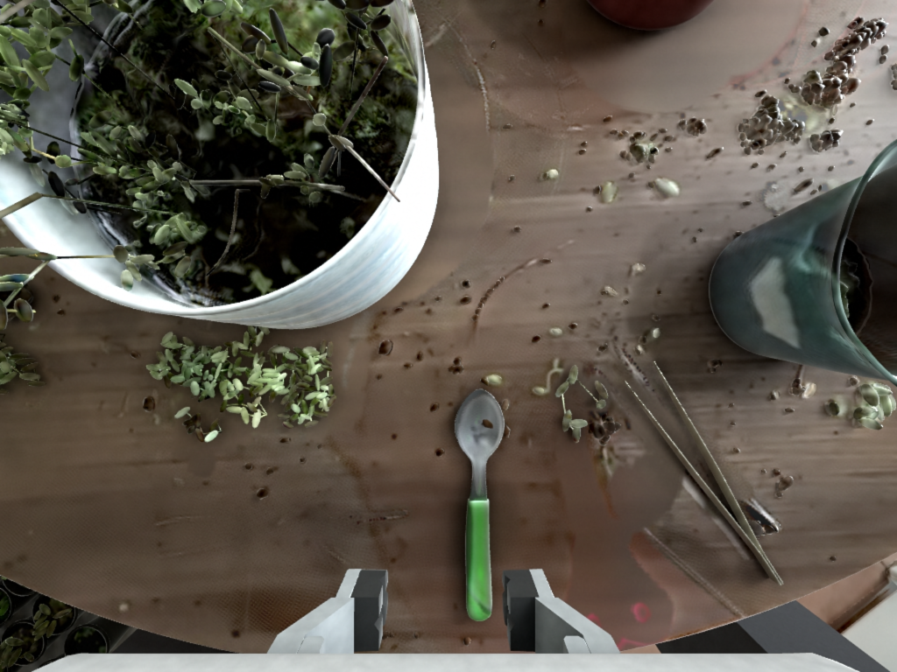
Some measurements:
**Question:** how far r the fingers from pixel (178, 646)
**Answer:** 30.2 cm

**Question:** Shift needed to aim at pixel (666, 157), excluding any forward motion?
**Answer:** Right by 13.6 cm, up by 20.6 cm

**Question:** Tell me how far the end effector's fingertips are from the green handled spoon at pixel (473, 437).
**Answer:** 9.1 cm

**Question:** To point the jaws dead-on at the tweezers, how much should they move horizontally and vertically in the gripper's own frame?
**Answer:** Right by 15.4 cm, up by 2.7 cm

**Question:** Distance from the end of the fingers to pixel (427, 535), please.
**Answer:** 9.1 cm

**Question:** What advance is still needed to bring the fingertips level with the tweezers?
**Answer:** 7.8 cm

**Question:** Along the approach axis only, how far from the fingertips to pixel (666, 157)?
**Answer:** 8.5 cm

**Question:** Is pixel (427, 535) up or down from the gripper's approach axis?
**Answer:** Down

